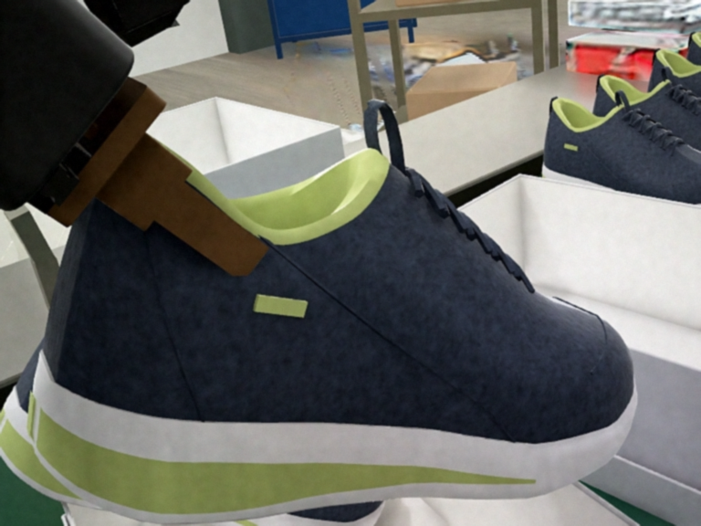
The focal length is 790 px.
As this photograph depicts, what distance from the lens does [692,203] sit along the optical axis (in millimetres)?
873

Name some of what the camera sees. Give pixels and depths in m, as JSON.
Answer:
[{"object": "navy shoe", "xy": [156, 402], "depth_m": 0.228}]

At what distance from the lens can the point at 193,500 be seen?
235 millimetres

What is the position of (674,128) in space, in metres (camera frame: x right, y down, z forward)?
(0.406, -0.169, 0.984)

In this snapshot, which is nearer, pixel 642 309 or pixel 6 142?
pixel 6 142

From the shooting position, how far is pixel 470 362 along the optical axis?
0.274 meters

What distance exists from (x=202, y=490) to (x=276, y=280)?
0.067 metres

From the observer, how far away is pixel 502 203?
0.763 metres

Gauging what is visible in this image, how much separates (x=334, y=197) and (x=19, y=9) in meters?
0.152

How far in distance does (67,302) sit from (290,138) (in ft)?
2.578

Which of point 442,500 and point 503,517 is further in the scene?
point 442,500

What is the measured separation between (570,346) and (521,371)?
0.035m

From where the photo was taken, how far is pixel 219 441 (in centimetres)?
23.5

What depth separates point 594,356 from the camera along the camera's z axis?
31.7 centimetres

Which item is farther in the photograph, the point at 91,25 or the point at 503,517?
the point at 503,517

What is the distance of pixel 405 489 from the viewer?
0.277 metres

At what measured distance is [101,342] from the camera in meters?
0.227

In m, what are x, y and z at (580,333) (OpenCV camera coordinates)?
(0.094, 0.029, 0.322)
